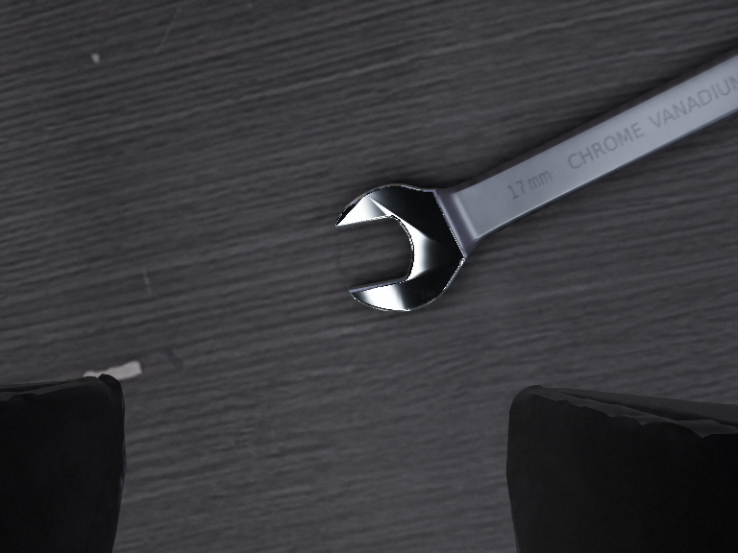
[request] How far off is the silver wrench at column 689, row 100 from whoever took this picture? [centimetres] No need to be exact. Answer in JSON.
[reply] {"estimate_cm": 26}
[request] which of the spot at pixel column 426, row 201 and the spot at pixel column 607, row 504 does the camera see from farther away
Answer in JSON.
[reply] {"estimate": "spot at pixel column 426, row 201"}
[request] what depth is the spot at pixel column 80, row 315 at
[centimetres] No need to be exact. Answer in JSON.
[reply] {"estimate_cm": 30}
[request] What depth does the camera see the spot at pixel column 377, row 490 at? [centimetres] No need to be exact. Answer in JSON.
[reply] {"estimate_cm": 29}
